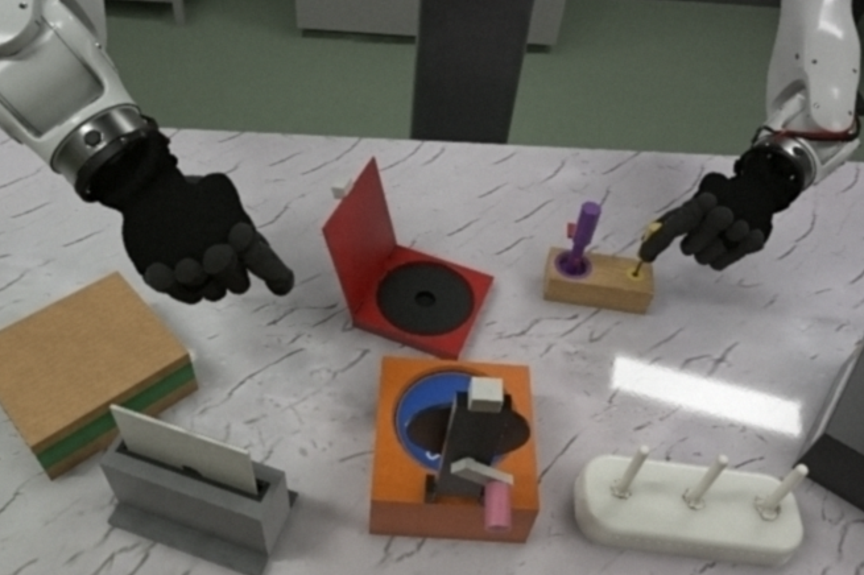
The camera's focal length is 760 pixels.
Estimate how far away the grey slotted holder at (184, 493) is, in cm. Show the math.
Actual size ≈ 17.9 cm
Edge pixels: (99, 462), (283, 530)
Size in the image = √((283 − 99)² + (530 − 462)²) = 196 px
Distance from the camera = focal length × actual size / size in the image = 760 × 17.9 / 196 = 69.4 cm
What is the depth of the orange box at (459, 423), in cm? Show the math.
Actual size ≈ 17.8 cm
Edge pixels: (452, 539), (464, 361)
Size in the image = √((464 − 452)² + (539 − 361)²) = 178 px
Distance from the camera = focal length × actual size / size in the image = 760 × 17.8 / 178 = 76.0 cm
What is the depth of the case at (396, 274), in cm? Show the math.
Actual size ≈ 22.0 cm
Edge pixels: (333, 211), (465, 344)
Size in the image = √((465 − 333)² + (344 − 211)²) = 187 px
Distance from the camera = focal length × actual size / size in the image = 760 × 22.0 / 187 = 89.4 cm
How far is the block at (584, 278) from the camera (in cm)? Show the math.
Actual size ≈ 13.4 cm
Edge pixels: (545, 273), (654, 289)
Size in the image = √((654 − 545)² + (289 − 273)²) = 110 px
Distance from the camera = focal length × actual size / size in the image = 760 × 13.4 / 110 = 92.6 cm
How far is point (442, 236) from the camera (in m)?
1.039
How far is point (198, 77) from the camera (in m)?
2.458
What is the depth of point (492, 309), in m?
0.960
